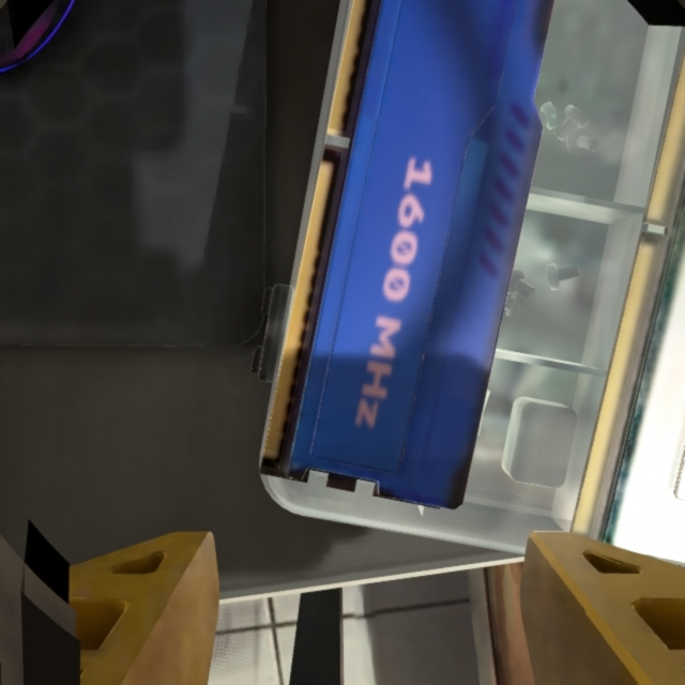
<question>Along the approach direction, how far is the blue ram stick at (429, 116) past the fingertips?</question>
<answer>1.7 inches.</answer>
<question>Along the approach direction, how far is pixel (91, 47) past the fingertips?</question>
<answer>4.1 inches.</answer>
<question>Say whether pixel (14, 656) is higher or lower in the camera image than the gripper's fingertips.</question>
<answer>Lower.</answer>
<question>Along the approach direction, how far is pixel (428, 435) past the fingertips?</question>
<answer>0.8 inches.</answer>
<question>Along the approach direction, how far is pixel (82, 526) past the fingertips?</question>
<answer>2.3 inches.</answer>
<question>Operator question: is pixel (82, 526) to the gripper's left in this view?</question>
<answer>Yes.</answer>
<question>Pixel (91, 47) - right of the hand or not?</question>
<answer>No.</answer>
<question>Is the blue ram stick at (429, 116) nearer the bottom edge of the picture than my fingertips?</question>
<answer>No.</answer>
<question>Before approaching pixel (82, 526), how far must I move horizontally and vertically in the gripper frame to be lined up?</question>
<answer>Left: 2.6 inches / down: 1.9 inches.</answer>
